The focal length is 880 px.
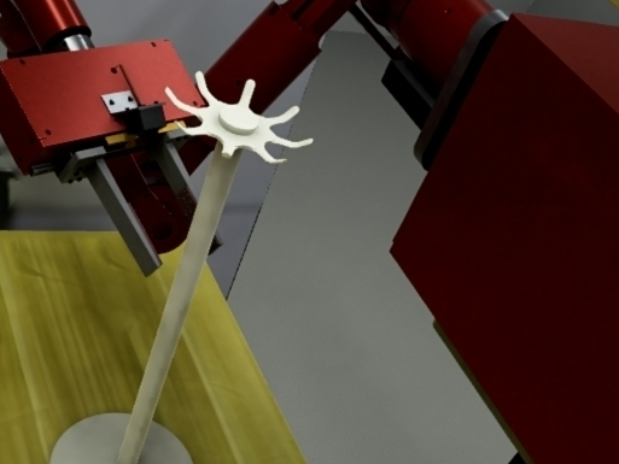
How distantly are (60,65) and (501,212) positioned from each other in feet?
1.14

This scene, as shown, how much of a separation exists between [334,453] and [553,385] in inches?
54.61

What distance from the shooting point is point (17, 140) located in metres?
0.66

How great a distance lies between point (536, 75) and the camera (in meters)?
0.63

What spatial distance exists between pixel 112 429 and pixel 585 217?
51.5 centimetres

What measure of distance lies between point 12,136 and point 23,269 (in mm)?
390

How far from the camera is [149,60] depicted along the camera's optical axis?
2.416ft

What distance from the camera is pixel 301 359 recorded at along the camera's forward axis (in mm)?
2139

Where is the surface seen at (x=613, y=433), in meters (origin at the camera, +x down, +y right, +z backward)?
(0.131, 0.197, -0.569)

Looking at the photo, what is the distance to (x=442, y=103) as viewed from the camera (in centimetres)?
72.9

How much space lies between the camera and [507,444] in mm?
2151

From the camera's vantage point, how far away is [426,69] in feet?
2.62

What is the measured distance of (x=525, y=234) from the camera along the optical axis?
2.085ft

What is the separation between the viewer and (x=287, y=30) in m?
0.83

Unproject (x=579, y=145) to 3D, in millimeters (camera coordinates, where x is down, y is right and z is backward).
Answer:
(-56, 177, -594)

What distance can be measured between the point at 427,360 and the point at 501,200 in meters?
1.69

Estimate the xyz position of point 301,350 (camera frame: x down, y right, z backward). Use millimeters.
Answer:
(293, -21, -2166)
